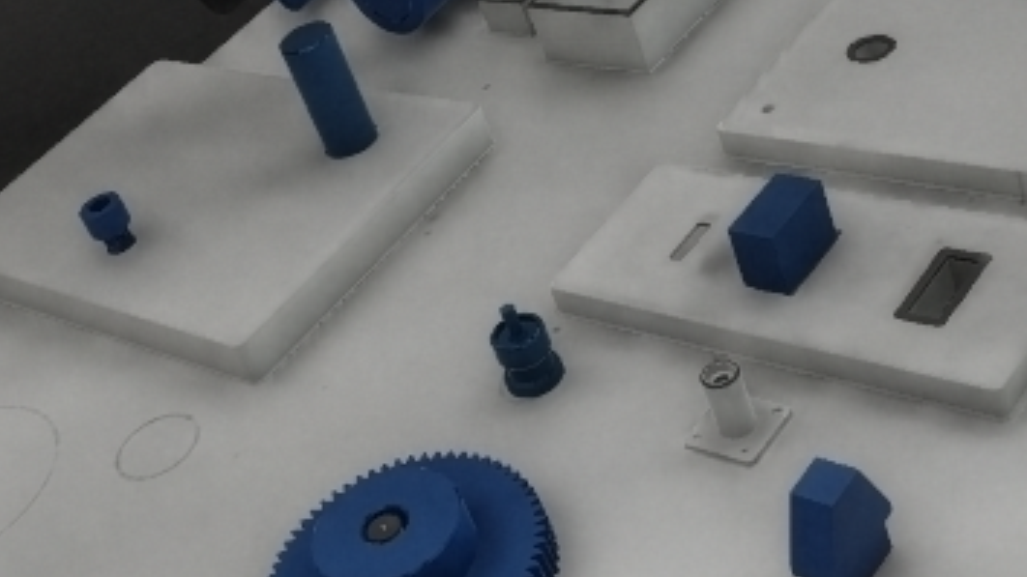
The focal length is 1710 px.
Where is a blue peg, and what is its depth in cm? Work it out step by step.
Location: (349, 123)
Edge pixels: (301, 26), (355, 153)
Span in the image = √((355 − 301)² + (153 − 26)²) = 138 px
True span ≈ 3.9 cm
Distance = focal length × true span ÷ span in the image = 1710 × 3.9 ÷ 138 = 48.3 cm
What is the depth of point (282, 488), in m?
0.41
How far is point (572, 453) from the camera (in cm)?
37.8
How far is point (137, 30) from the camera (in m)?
0.66
